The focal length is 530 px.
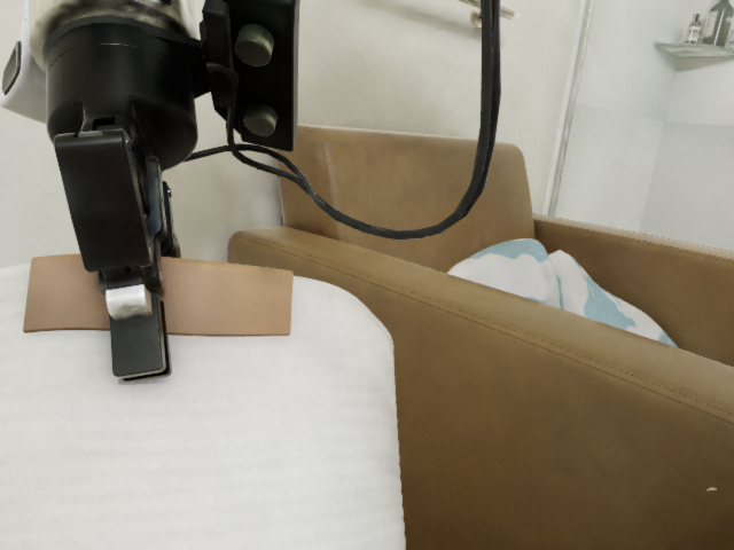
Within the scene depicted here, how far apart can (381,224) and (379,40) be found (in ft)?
1.228

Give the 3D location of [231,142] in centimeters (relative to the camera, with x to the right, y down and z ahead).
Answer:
(-9.3, -9.0, 36.5)

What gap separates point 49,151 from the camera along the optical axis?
0.663 meters

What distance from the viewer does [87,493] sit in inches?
8.95

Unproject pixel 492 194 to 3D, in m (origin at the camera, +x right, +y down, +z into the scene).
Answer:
(0.245, -0.158, 1.043)

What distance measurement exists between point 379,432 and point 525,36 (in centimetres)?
122.6

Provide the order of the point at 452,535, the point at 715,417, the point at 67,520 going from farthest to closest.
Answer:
the point at 452,535
the point at 715,417
the point at 67,520

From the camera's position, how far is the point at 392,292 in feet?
1.891

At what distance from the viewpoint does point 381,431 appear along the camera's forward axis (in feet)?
1.091

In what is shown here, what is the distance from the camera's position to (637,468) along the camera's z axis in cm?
40.3

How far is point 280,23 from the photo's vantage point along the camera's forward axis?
273 mm

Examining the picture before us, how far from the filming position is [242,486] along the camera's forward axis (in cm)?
24.8

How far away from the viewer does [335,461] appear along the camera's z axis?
0.284 meters

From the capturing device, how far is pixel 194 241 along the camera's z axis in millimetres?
827

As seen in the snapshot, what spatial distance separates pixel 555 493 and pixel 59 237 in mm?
654

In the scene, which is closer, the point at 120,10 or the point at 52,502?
the point at 52,502

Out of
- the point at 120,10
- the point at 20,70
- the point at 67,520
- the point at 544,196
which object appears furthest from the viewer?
the point at 544,196

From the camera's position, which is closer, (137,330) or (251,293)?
(137,330)

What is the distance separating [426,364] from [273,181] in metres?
0.483

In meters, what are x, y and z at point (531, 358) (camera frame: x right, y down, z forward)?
(0.142, 0.072, 0.460)

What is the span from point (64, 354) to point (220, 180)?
2.030ft

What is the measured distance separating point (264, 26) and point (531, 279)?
66.6cm

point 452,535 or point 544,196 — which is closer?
point 452,535
